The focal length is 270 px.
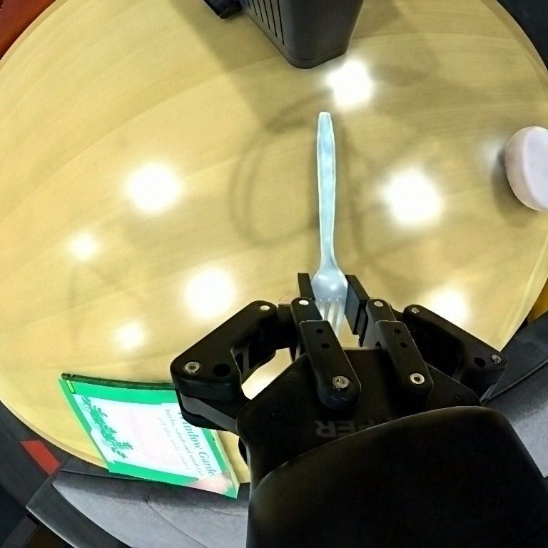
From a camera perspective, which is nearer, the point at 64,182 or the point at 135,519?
the point at 64,182

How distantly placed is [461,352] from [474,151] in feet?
0.62

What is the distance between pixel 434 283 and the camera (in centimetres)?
21.0

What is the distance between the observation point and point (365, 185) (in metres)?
0.20

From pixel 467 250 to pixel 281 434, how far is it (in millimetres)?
225

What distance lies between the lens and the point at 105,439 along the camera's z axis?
0.30 meters

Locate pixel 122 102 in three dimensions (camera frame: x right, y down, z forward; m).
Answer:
(-0.144, -0.163, 0.197)

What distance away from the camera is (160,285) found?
23.7 cm

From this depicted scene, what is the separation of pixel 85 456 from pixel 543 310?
1498 millimetres

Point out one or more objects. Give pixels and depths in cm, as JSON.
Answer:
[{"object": "utensil", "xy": [331, 284], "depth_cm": 15.9}]

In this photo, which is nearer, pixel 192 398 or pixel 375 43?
pixel 192 398

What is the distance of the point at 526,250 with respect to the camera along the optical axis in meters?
0.19

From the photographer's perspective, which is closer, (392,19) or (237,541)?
(392,19)

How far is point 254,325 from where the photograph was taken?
109mm

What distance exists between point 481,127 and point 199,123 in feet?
0.81

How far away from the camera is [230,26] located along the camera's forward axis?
0.17 metres

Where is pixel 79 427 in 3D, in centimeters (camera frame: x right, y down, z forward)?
(-32.1, 25.3, 32.3)

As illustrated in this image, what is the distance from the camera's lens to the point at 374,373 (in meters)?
0.09
